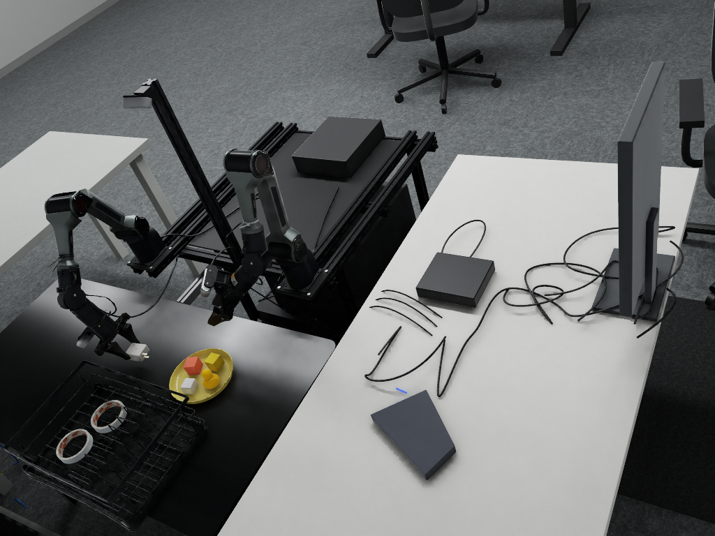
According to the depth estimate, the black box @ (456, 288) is 1.6 metres from the camera.
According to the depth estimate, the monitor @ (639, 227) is 1.3 metres from the camera.
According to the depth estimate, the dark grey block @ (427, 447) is 1.4 metres from the camera.
